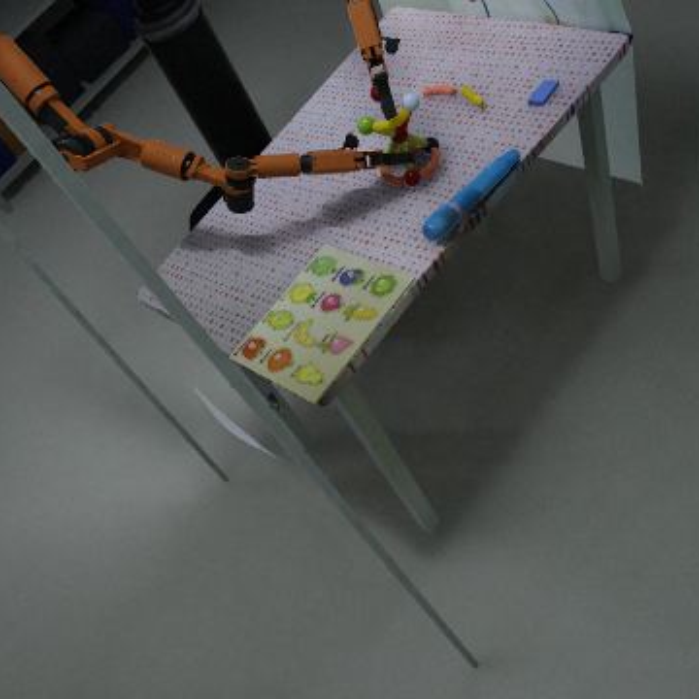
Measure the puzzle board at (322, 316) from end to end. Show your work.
Physical span ≈ 29.7 cm
Endpoints: (271, 381), (368, 260)
Apparent span = √((368 - 271)² + (381 - 260)²) = 155 px
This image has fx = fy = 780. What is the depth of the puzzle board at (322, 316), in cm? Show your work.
Distance = focal length · physical span / apparent span = 780 · 29.7 / 155 = 149.5 cm
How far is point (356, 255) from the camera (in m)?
1.49
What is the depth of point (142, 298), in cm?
165.3
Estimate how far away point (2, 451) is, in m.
2.63
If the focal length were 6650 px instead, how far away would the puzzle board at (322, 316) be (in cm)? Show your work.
Distance = focal length · physical span / apparent span = 6650 · 29.7 / 155 = 1274.2 cm
